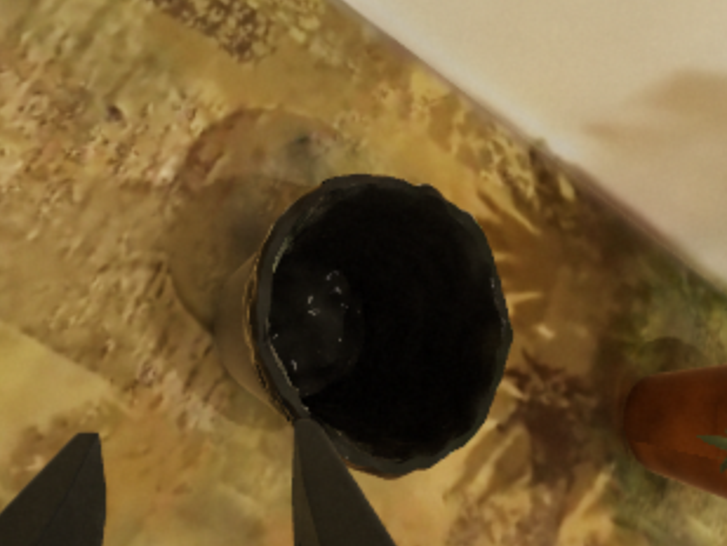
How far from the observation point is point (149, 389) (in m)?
0.86

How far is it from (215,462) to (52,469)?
83.5 cm

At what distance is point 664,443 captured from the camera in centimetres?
113.4

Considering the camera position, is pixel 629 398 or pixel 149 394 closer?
pixel 149 394

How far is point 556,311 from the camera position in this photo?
1.17 m

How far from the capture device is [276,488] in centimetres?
92.6

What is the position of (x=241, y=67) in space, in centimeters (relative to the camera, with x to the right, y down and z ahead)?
(-15.7, -26.4, 95.0)

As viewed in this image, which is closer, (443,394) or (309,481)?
(309,481)

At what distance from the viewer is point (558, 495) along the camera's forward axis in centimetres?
113.3

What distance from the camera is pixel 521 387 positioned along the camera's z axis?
1120 millimetres

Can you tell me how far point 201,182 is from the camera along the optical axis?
0.91 metres

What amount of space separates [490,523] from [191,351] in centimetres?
46.8

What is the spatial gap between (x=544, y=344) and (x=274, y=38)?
57.4cm

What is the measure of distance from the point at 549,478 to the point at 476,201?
0.39 metres

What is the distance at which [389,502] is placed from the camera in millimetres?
1000

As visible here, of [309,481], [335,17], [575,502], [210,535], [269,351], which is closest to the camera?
[309,481]

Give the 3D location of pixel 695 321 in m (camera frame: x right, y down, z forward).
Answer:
(0.511, 0.070, 1.303)
